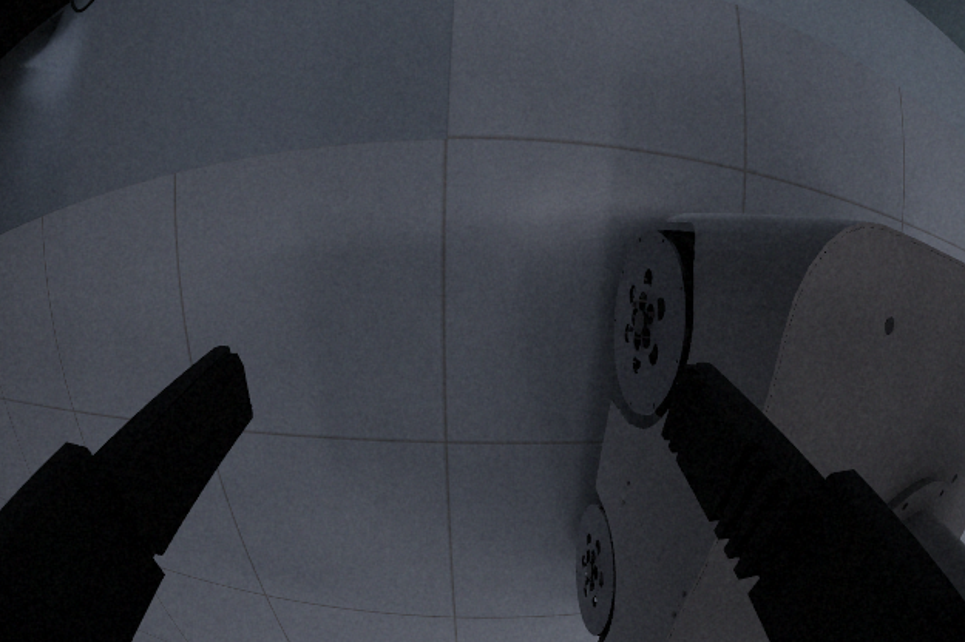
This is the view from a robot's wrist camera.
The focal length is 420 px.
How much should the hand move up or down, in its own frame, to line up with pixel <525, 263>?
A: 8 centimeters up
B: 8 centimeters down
B

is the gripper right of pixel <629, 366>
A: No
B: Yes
A

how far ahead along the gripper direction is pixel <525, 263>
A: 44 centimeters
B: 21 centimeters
A

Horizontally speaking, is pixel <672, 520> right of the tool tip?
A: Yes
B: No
A

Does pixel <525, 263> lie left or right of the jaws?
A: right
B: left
A

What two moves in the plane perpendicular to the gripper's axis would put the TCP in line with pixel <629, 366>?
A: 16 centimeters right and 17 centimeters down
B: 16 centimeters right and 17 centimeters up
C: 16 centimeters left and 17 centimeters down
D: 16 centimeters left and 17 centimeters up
A

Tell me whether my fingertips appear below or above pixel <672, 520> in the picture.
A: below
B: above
B

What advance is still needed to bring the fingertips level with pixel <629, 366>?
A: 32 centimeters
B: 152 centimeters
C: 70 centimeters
A

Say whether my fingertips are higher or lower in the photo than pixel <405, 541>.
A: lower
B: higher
B

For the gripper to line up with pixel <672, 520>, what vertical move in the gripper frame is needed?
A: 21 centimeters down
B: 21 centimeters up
A

